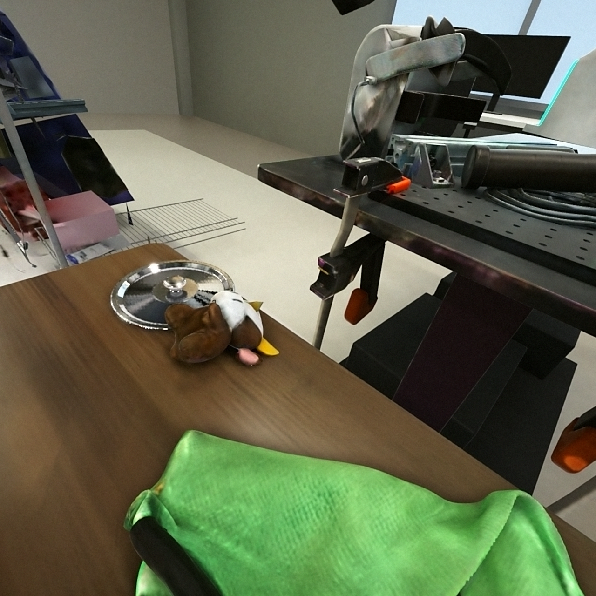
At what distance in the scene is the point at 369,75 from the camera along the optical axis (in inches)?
13.73

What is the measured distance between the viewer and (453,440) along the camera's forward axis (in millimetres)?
738

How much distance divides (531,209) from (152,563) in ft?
1.263

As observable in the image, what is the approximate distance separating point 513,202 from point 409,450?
0.277 m

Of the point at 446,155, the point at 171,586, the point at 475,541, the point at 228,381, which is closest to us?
the point at 171,586

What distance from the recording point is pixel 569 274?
0.757ft

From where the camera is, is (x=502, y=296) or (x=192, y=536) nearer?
(x=192, y=536)

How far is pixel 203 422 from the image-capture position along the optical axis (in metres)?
0.173

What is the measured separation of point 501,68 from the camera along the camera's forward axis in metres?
0.401

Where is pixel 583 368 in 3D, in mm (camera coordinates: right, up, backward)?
(1233, -305, -1316)

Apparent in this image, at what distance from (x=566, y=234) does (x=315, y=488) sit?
0.303 m

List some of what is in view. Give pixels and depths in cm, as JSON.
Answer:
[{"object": "black cylinder", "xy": [539, 167], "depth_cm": 30.3}, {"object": "brown white plush toy", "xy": [194, 324], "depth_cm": 19.3}]

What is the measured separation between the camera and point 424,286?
1.708 metres

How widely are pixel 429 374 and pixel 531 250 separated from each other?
208 mm

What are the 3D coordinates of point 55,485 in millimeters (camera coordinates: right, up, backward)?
(-112, -87, -140)

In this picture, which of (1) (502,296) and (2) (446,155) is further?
(2) (446,155)

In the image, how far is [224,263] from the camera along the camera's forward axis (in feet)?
5.406

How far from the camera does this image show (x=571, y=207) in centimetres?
29.1
